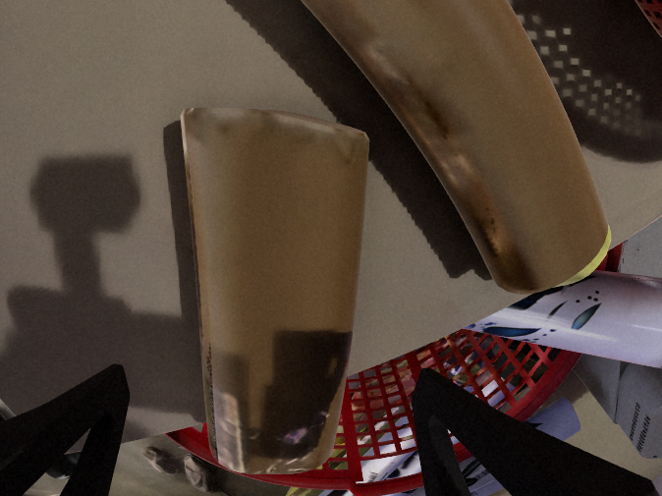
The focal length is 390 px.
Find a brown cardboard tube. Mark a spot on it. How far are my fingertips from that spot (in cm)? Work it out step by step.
Where the fingertips would meet: pixel (271, 387), depth ≈ 11.0 cm
Brown cardboard tube: pixel (258, 240), depth ≈ 11.7 cm
Ahead = object depth - fingertip depth = 11.7 - 11.0 = 0.7 cm
Right of the fingertips ≈ -0.4 cm
Down from the fingertips ≈ -4.3 cm
Straight-line distance = √(ahead² + right² + down²) = √(0.7² + (-0.4)² + (-4.3)²) = 4.4 cm
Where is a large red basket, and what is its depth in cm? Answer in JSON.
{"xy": [337, 477], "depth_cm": 39.9}
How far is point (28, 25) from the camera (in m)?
0.126
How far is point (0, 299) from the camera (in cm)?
18.3
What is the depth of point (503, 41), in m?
0.086
